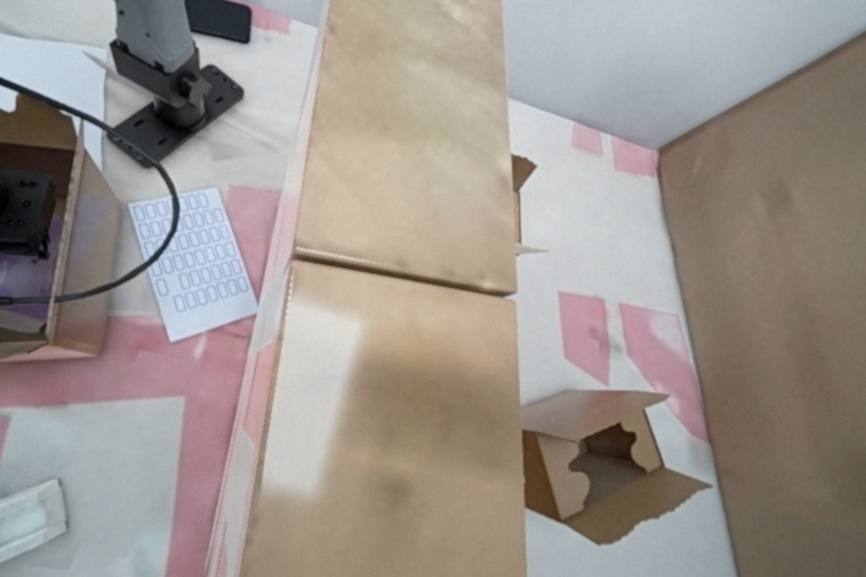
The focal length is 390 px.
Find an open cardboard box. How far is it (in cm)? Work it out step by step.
Pixel: (620, 474)
Edge pixels: (568, 389), (633, 528)
Size in the image = √((633 − 568)² + (528 − 389)²) = 153 px
Actual size ≈ 22.6 cm
Distance from the camera = focal length × actual size ÷ size in the image = 390 × 22.6 ÷ 153 = 57.6 cm
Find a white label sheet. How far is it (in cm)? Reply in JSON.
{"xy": [190, 285], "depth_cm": 52.1}
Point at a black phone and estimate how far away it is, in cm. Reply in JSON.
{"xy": [224, 13], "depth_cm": 65.4}
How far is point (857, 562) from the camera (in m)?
0.58
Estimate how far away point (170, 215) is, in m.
0.54
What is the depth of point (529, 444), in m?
0.50
